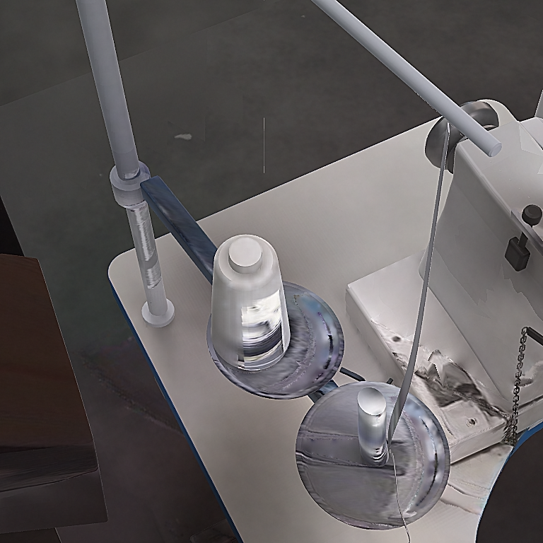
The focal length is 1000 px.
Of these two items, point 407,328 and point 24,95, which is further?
point 24,95

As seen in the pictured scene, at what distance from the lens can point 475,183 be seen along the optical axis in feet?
3.283

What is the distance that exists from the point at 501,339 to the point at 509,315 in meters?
0.035

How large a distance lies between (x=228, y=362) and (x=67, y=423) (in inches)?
12.30

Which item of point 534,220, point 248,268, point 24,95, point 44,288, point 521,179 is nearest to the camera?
point 248,268

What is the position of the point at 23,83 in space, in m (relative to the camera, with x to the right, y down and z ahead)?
(-0.609, -0.461, 2.448)

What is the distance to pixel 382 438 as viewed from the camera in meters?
0.738

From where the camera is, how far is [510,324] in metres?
1.031

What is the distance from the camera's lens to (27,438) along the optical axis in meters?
1.070

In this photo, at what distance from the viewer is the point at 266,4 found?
8.486ft

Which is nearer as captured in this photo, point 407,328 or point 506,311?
point 506,311

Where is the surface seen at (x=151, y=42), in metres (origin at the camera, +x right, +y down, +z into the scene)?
(-0.303, -0.580, 2.519)

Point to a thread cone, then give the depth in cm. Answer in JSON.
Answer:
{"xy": [252, 283], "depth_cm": 74.9}

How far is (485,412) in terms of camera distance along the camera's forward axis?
1.069 metres

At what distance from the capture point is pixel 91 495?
3.813 feet

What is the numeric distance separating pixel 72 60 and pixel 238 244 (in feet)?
6.125

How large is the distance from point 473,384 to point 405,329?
98mm

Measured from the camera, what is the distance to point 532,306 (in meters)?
0.991
